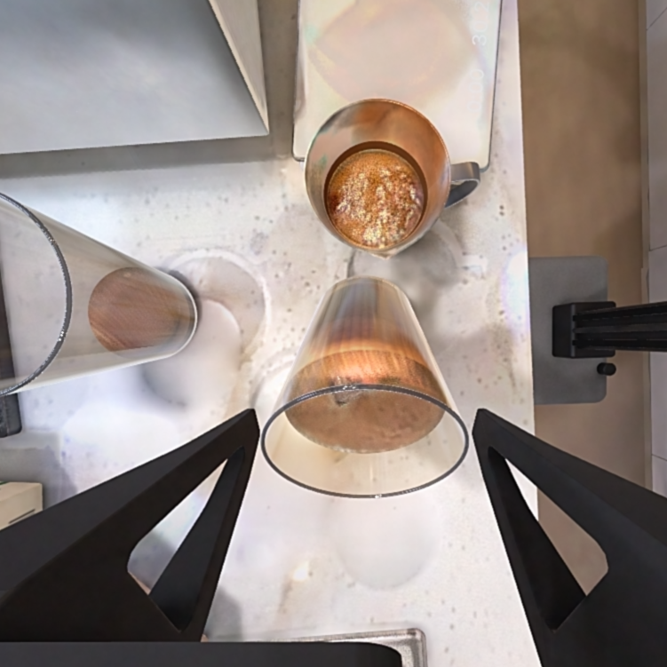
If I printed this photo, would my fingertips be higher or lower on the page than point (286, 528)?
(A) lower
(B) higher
B
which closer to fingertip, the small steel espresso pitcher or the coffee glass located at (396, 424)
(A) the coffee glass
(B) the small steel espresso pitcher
A
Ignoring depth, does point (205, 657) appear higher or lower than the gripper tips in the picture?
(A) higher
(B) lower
B
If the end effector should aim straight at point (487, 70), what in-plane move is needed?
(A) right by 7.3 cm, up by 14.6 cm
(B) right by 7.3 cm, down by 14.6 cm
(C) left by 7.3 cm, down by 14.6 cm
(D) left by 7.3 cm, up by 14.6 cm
A
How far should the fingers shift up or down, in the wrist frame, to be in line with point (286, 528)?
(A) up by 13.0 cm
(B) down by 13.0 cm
B
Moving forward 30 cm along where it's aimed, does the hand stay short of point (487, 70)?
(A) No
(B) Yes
A
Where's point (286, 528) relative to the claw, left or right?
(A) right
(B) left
B
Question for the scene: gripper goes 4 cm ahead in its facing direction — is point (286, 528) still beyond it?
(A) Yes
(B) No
B
